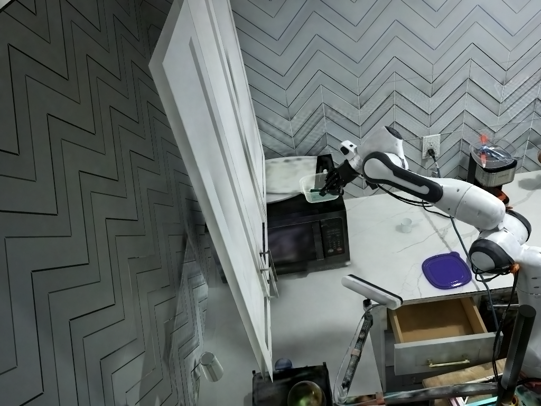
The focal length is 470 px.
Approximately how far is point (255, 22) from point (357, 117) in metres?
0.59

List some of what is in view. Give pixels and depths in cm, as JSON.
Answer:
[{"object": "purple plastic lid", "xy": [442, 269], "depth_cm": 189.2}, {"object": "tumbler", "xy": [207, 363], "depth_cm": 163.6}, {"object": "clear plastic container", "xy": [489, 163], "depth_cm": 187.5}]

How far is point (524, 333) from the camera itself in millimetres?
941

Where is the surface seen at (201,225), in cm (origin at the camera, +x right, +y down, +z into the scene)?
(-30.9, 10.0, 208.2)

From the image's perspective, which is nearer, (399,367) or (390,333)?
(399,367)

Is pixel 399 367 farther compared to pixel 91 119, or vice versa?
pixel 399 367

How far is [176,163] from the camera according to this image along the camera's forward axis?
184.6 cm

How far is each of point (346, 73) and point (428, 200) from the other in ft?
2.44

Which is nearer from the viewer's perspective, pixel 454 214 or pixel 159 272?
pixel 454 214

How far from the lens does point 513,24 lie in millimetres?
1765

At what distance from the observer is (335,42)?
5.878ft

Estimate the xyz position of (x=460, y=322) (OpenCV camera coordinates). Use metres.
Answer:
(0.785, 0.491, 1.927)

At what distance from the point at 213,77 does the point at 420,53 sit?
1097mm

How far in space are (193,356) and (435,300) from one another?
94.8 centimetres

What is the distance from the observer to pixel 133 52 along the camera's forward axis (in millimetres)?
1538

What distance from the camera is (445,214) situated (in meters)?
2.12

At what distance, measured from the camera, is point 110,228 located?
1166 mm

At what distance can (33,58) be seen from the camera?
935 mm
